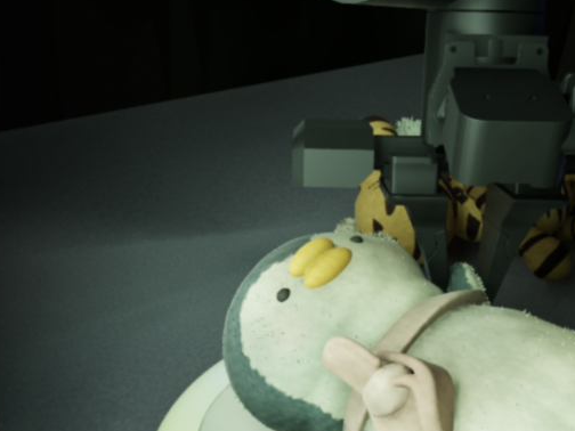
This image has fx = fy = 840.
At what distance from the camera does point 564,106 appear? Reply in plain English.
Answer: I'd say 35.1 cm.
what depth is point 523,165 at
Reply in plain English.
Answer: It's 34.9 cm away.
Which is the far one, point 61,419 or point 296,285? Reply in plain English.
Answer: That's point 61,419.
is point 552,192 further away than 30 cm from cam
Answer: Yes.
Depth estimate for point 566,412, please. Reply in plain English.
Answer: Roughly 29.6 cm.
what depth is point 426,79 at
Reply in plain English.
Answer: It's roughly 41.4 cm from the lens.
